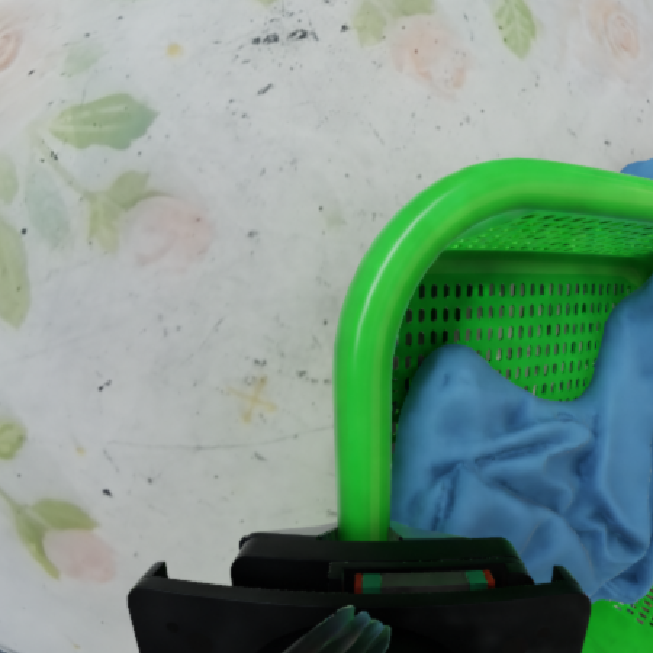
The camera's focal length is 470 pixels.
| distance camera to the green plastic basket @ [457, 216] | 127mm |
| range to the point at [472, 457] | 214mm |
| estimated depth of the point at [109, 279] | 205mm |
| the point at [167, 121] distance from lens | 197mm |
